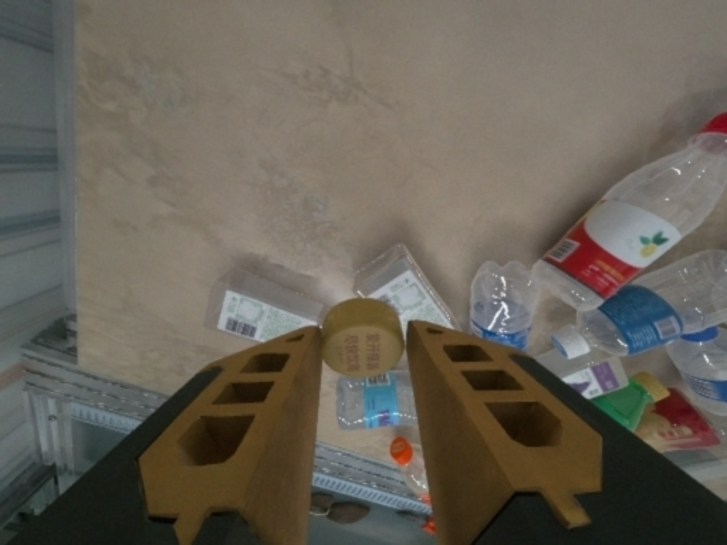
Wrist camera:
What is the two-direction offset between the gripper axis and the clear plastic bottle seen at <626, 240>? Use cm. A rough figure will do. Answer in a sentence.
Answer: In the gripper's own frame, pointing the fingers straight at the clear plastic bottle seen at <626, 240> calls for a shift of 21cm right and 1cm down.
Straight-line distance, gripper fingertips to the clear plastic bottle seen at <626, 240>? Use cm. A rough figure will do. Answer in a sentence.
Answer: The clear plastic bottle seen at <626, 240> is 23cm away.
